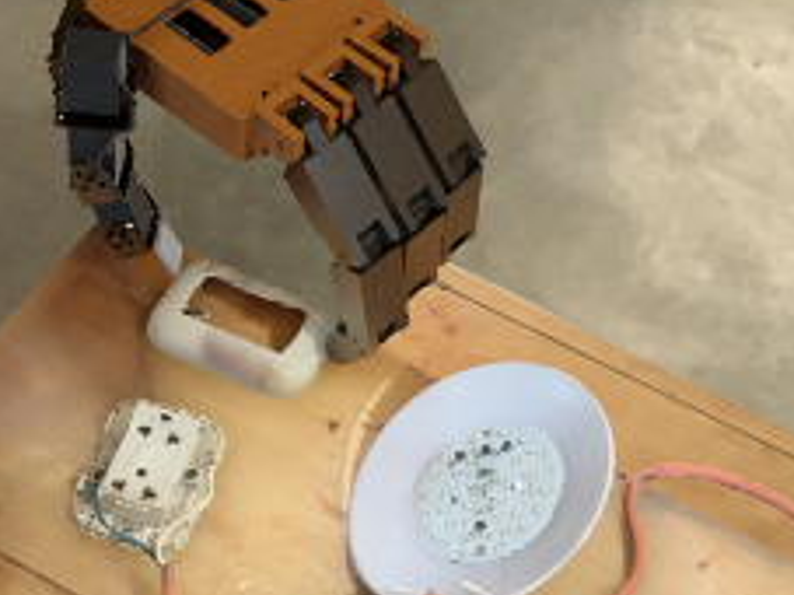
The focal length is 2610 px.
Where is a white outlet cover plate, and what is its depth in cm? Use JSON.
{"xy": [299, 369], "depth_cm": 143.8}
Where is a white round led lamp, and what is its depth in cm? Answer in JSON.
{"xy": [470, 491], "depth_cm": 137.1}
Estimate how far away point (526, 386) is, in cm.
138.8
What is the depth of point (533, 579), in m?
1.31
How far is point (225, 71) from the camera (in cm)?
137.6
